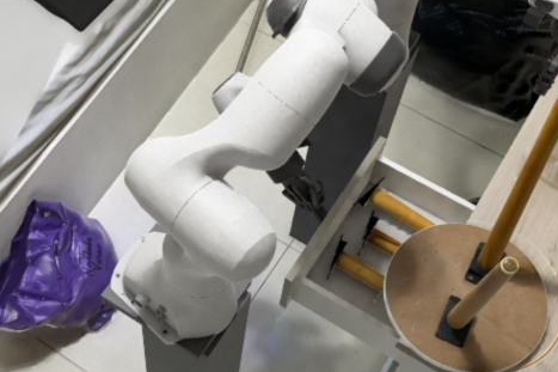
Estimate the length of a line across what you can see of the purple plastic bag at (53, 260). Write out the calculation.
True span ≈ 30.2 cm
Edge pixels: (50, 326), (56, 202)
Span in pixels = sqrt((56 - 50)^2 + (326 - 202)^2) = 124 px
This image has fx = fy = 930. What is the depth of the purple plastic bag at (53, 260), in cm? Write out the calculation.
Depth = focal length * true span / span in pixels = 930 * 30.2 / 124 = 226.5 cm
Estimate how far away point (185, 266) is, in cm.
136.2
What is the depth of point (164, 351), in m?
1.702
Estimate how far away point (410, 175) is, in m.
1.854
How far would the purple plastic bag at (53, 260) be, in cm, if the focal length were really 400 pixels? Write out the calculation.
Depth = focal length * true span / span in pixels = 400 * 30.2 / 124 = 97.4 cm
